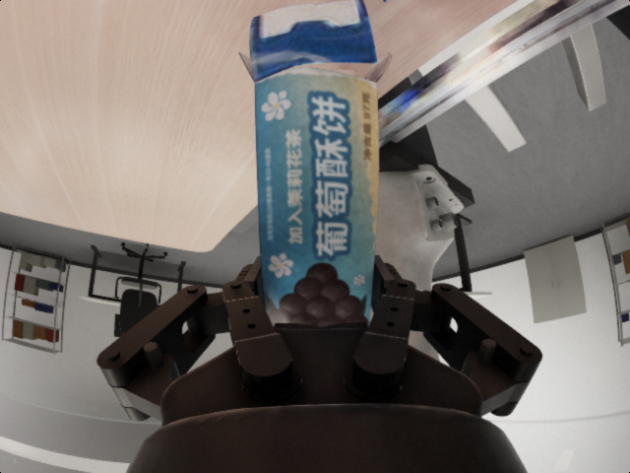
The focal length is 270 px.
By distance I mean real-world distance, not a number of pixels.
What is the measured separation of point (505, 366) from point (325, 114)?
0.367 feet

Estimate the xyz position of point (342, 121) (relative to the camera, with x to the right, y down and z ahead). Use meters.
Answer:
(0.011, -0.048, 0.105)

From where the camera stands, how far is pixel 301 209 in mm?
115

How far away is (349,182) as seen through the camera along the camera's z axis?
114 millimetres

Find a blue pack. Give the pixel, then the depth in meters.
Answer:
[317, 236], 0.119 meters

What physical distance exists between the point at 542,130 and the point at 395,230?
1.547m

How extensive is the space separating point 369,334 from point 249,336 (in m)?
0.032

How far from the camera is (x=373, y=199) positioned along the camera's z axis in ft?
0.386

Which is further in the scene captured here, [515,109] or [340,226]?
[515,109]

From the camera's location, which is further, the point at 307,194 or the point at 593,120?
the point at 593,120

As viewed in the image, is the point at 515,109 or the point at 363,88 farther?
the point at 515,109

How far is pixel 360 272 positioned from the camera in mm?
126

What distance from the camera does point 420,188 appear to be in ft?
1.029

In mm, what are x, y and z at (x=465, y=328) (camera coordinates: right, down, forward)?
(53, 33, 82)

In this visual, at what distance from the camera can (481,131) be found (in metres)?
1.167

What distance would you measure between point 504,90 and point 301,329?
1353mm

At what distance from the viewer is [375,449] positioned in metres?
0.020

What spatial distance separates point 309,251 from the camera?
0.121m
